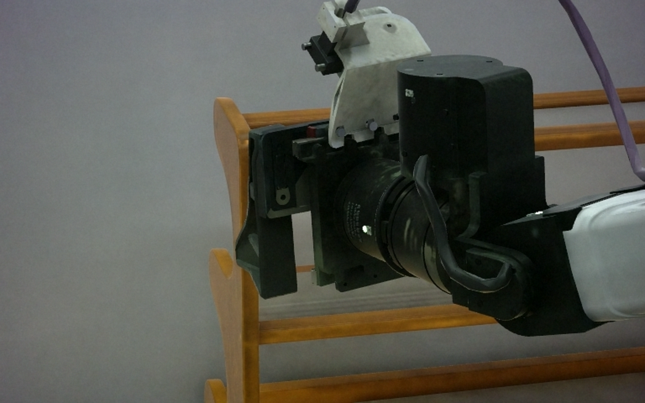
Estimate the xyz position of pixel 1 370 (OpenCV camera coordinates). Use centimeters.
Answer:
(-26.3, 13.9, 133.3)

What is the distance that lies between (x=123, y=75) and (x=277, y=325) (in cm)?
25.0

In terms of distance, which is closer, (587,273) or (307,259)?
(587,273)

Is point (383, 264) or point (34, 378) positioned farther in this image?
point (34, 378)

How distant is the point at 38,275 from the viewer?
1313 millimetres

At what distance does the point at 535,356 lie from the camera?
145.6 centimetres

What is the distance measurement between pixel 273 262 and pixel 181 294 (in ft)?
1.369

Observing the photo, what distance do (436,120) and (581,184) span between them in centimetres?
60.5

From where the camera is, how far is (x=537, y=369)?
140.9 cm

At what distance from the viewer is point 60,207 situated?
1298 millimetres

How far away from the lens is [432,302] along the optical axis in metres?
1.226

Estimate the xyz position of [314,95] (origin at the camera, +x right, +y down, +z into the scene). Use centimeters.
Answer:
(-0.6, -8.6, 131.7)

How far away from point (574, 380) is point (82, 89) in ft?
1.621

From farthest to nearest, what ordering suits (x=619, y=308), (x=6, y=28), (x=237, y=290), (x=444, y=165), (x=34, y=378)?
(x=34, y=378) → (x=6, y=28) → (x=237, y=290) → (x=444, y=165) → (x=619, y=308)

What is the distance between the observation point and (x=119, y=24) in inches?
49.56

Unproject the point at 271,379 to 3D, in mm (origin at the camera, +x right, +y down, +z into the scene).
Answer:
(-44, 153, 1396)

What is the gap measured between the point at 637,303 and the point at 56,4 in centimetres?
63.6

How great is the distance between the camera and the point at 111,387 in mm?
1361

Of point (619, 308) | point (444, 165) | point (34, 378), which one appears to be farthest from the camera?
point (34, 378)

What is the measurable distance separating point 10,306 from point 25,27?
0.758ft

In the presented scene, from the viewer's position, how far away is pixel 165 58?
1.277 metres

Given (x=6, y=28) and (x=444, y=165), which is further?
(x=6, y=28)

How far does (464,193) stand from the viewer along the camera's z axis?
83.0 cm
